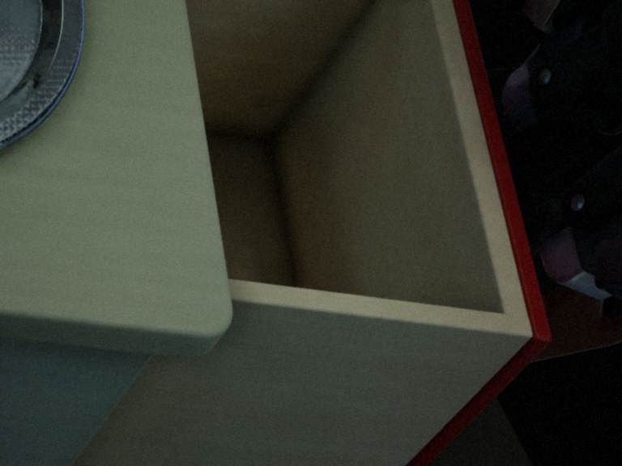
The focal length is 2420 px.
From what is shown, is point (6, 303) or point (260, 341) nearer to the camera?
point (6, 303)

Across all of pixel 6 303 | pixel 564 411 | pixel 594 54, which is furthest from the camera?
pixel 564 411

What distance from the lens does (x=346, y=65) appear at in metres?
0.59

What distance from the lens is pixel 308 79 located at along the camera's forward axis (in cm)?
60.2

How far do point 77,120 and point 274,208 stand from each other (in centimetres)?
14.7

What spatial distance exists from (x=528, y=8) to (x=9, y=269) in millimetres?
176

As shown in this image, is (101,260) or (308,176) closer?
(101,260)

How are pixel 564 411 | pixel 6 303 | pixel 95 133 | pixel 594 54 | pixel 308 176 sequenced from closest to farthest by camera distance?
pixel 6 303
pixel 95 133
pixel 594 54
pixel 308 176
pixel 564 411

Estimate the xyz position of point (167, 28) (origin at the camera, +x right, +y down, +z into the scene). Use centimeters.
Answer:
(-2.9, -4.2, 49.1)

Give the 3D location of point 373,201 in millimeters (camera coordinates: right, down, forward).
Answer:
(15, -8, 568)

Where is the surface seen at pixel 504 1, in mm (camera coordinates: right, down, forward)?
(70, -84, 877)

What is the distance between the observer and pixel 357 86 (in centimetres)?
58.2

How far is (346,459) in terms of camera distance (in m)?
0.54

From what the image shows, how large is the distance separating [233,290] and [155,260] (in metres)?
0.03

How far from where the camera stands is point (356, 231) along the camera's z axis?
573 millimetres

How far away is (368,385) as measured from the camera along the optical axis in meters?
0.52

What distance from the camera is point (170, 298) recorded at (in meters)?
0.45

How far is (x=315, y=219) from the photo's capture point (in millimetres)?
594

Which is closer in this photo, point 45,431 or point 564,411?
point 45,431

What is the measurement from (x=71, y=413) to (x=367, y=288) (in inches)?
4.17

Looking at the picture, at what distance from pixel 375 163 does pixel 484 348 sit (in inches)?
2.94

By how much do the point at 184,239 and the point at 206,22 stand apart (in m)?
0.13

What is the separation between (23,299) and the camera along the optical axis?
0.44 metres
